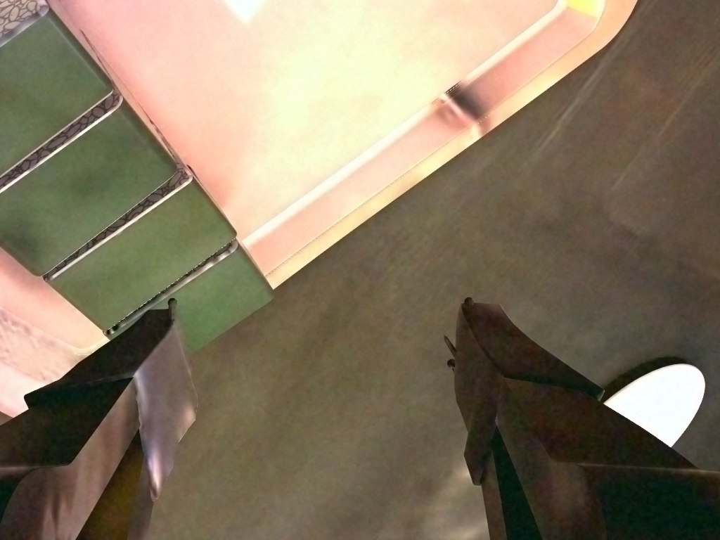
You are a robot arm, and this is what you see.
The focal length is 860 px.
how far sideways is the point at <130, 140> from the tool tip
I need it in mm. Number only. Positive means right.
-37

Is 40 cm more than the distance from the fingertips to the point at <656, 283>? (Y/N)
Y

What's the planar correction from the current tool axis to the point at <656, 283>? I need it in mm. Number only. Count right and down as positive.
140, 98

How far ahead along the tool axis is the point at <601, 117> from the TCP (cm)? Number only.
14.6

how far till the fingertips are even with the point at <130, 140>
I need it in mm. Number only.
18

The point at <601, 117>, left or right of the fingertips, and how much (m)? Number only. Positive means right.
0.090

